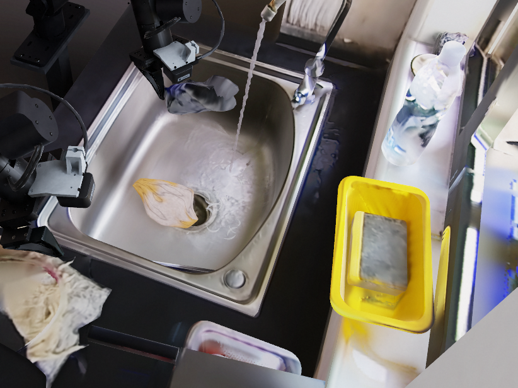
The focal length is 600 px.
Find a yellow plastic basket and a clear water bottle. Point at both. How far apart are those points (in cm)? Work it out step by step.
Yellow plastic basket: at (393, 314), depth ≈ 80.8 cm
Clear water bottle: at (411, 120), depth ≈ 88.2 cm
Gap across the image ≈ 27.2 cm
Depth gap = 88.2 - 80.8 = 7.4 cm
Total distance = √(gap across the image² + depth gap²) = √(27.2² + 7.4²) = 28.2 cm
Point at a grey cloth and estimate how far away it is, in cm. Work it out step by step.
Location: (193, 95)
Edges: (200, 81), (203, 111)
Apparent size = √((203 - 200)² + (111 - 81)²) = 30 px
Physical size ≈ 5.7 cm
Distance = focal length · physical size / apparent size = 600 · 5.7 / 30 = 114.0 cm
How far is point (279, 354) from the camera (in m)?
0.720
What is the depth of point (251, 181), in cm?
133.9
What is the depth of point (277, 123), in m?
1.305
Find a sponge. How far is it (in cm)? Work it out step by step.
Location: (371, 266)
Edges: (349, 250), (407, 256)
Apparent size = √((407 - 349)² + (256 - 250)²) = 58 px
Physical size ≈ 7.8 cm
Distance = focal length · physical size / apparent size = 600 · 7.8 / 58 = 80.7 cm
